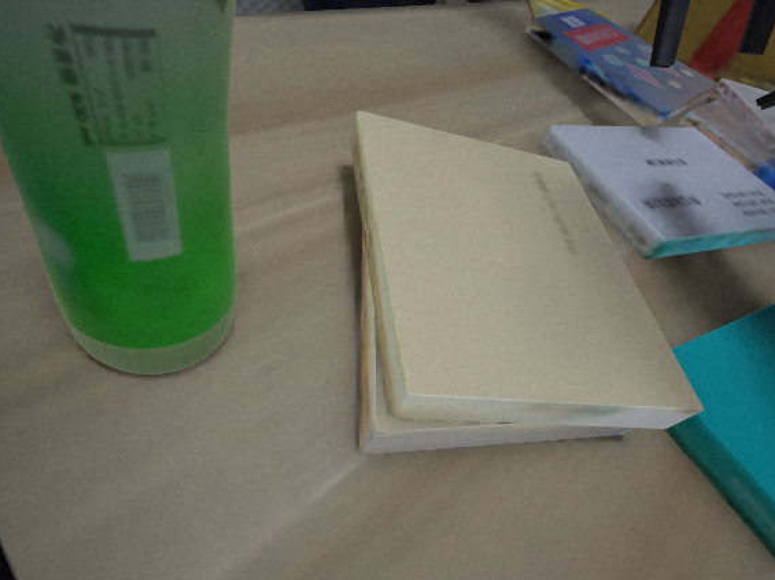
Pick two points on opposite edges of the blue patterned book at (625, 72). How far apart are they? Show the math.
Real span ~ 20.8 cm
Endpoints: (532, 17), (687, 108)
Apparent span = sqrt((687 - 532)**2 + (108 - 17)**2) = 180 px
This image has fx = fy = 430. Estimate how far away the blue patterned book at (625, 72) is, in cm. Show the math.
Distance = focal length * real span / apparent span = 430 * 20.8 / 180 = 49.7 cm
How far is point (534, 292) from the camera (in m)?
0.193
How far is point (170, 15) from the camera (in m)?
0.081
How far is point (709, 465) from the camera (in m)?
0.204
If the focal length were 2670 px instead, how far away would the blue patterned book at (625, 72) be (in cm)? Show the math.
Distance = focal length * real span / apparent span = 2670 * 20.8 / 180 = 308.5 cm
